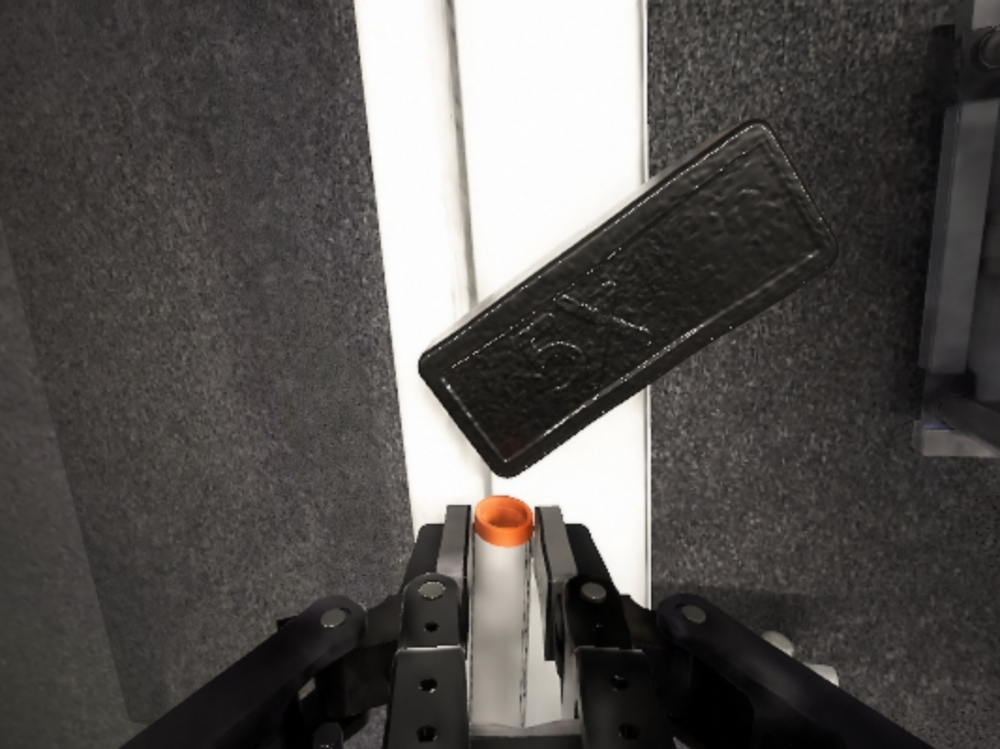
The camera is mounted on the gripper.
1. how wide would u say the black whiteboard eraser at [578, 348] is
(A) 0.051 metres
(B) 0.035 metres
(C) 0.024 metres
(A) 0.051 metres
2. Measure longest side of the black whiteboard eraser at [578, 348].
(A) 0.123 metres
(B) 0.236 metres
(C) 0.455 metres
(A) 0.123 metres
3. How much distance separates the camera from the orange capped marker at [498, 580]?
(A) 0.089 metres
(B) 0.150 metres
(B) 0.150 metres
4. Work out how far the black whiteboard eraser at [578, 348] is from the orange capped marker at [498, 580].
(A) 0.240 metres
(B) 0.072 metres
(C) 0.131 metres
(B) 0.072 metres
